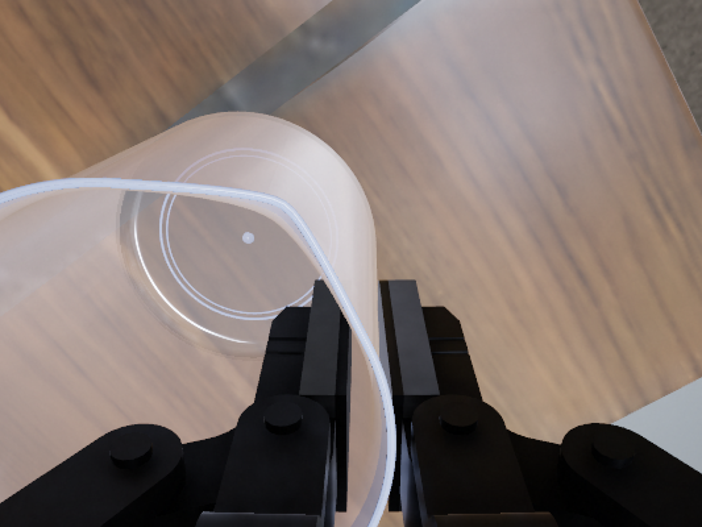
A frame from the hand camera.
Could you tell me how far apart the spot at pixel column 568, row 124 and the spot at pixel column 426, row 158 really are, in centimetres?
Somewhere around 5.6 centimetres.
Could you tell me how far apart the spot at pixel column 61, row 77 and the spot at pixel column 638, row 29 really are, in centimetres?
Somewhere around 21.3 centimetres.
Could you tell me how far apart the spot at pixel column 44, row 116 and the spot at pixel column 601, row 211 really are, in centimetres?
Somewhere around 22.1 centimetres.
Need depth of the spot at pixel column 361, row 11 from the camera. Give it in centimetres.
It's about 26.1 centimetres away.
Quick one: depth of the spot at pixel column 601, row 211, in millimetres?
Looks like 297 millimetres.
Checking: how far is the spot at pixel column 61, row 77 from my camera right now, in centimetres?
Around 26.8 centimetres.
